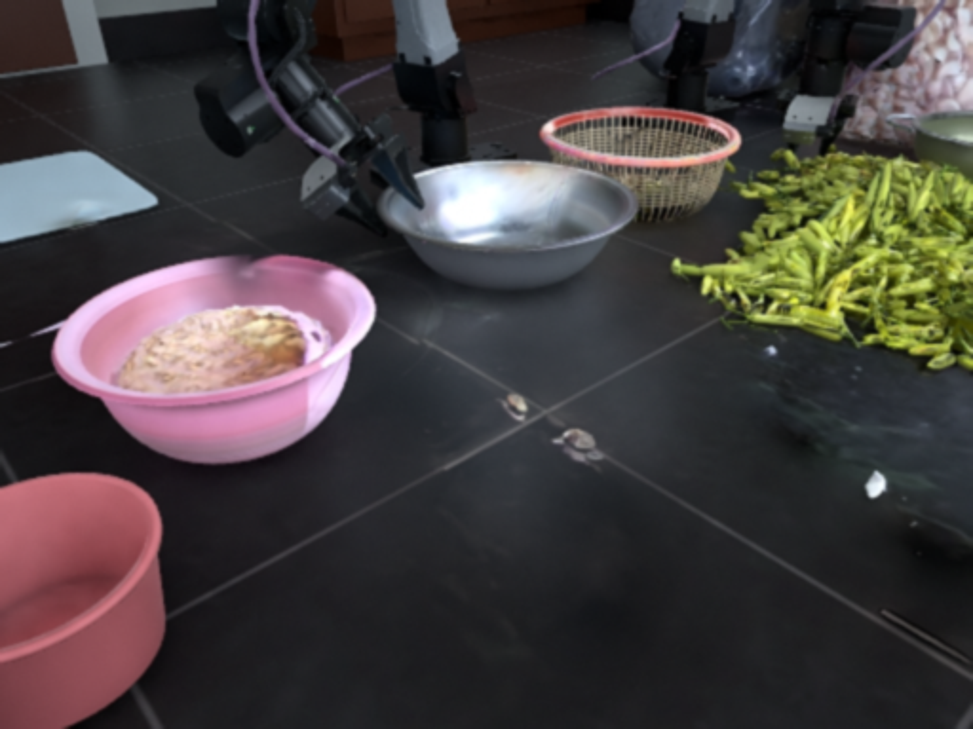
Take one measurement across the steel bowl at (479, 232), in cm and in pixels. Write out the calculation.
Actual size ≈ 23.3 cm
Edges: (387, 224), (626, 224)
Apparent size = 626 - 387 = 239 px
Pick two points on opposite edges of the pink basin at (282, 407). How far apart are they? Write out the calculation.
Actual size ≈ 19.5 cm
Edges: (51, 358), (349, 358)
Apparent size = 349 - 51 = 298 px
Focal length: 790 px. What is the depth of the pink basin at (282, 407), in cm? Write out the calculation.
Depth = focal length · actual size / apparent size = 790 · 19.5 / 298 = 51.7 cm
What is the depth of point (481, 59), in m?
1.905
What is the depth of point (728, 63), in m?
1.431
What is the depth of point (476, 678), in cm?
42.0
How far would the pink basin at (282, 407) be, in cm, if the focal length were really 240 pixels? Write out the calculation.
Depth = focal length · actual size / apparent size = 240 · 19.5 / 298 = 15.7 cm
